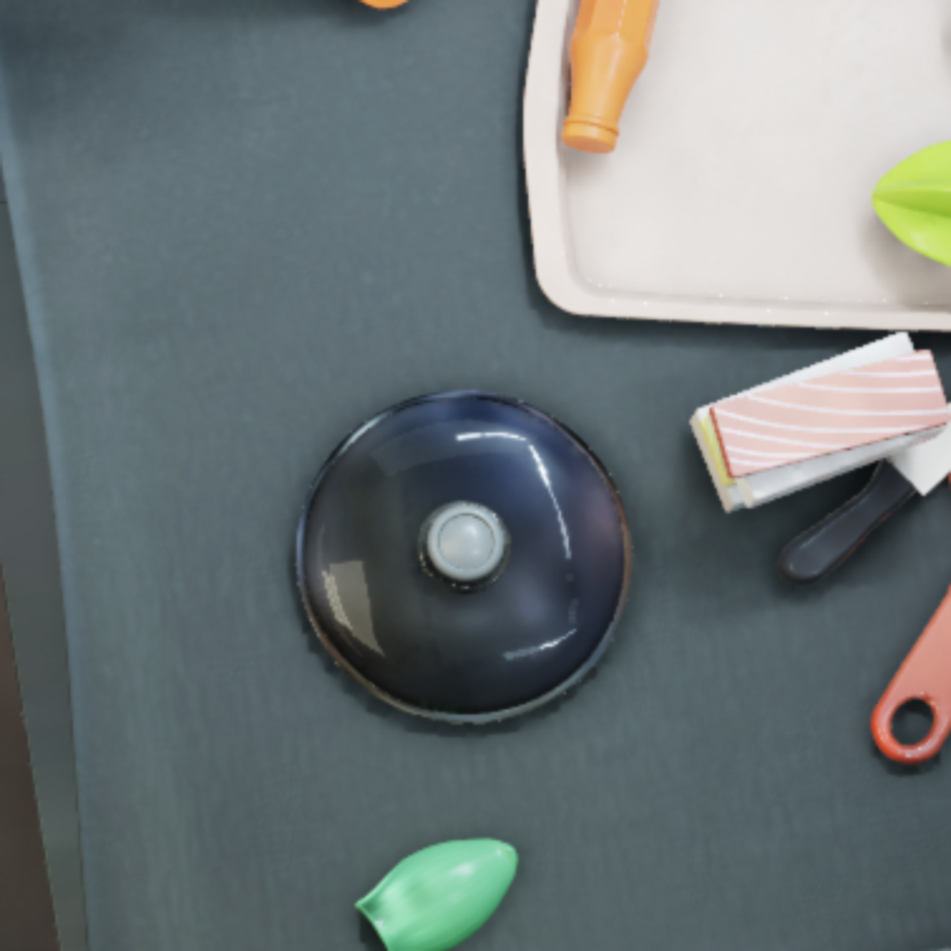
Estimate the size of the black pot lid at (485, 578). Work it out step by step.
Actual span ≈ 12.0 cm
Opposite edges: (345, 438), (583, 676)
Span in pixels = √((583 - 345)² + (676 - 438)²) = 337 px
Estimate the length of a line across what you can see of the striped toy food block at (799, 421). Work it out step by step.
Actual span ≈ 7.7 cm
Opposite edges: (719, 442), (940, 386)
Span in pixels = √((940 - 719)² + (442 - 386)²) = 228 px
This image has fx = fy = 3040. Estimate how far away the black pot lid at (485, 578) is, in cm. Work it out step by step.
Depth = focal length · actual span / span in pixels = 3040 · 12.0 / 337 = 108.2 cm
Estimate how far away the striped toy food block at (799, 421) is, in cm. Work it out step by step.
Depth = focal length · actual span / span in pixels = 3040 · 7.7 / 228 = 102.7 cm
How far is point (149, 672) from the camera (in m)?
1.104
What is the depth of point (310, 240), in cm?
113.1
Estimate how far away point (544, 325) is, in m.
1.116
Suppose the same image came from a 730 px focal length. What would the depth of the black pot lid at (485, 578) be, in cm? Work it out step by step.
Depth = focal length · actual span / span in pixels = 730 · 12.0 / 337 = 26.0 cm
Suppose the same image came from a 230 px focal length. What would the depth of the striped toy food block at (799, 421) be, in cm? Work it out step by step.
Depth = focal length · actual span / span in pixels = 230 · 7.7 / 228 = 7.8 cm
